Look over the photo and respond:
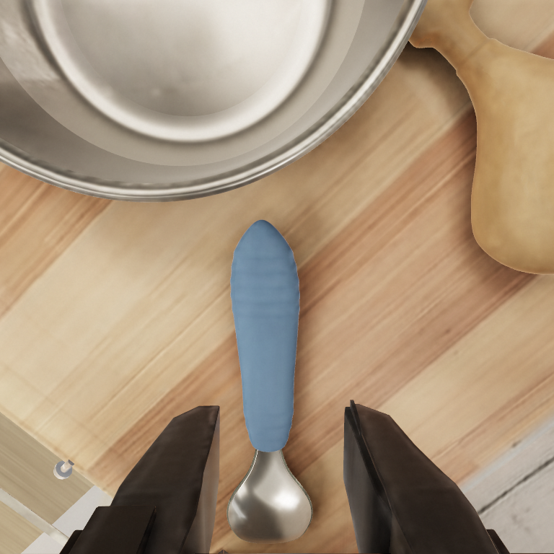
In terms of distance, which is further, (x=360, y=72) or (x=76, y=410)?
(x=76, y=410)

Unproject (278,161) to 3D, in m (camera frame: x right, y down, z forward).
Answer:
(0.000, -0.024, 0.081)

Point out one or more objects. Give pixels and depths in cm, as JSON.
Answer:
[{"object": "spoon", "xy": [258, 319], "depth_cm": 12.6}]

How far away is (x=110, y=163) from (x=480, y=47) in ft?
0.34

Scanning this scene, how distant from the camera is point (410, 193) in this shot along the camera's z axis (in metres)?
0.13

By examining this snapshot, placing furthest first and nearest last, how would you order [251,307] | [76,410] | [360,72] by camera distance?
[76,410] > [251,307] > [360,72]

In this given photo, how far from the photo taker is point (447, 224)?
132 millimetres

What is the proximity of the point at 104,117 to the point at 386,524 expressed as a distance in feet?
0.42

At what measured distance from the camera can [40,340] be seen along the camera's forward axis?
0.14m

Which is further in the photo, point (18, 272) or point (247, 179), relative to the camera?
point (18, 272)

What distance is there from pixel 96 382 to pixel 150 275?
0.05 meters

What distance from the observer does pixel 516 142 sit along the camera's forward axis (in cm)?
10.3

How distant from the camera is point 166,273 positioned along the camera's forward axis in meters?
0.13

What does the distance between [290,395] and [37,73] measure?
12.7 cm

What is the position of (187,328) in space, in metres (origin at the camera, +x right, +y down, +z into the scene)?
(-0.032, 0.019, 0.139)

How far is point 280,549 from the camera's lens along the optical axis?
16.3 centimetres

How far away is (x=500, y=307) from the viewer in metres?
0.14

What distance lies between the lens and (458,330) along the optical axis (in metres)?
0.14
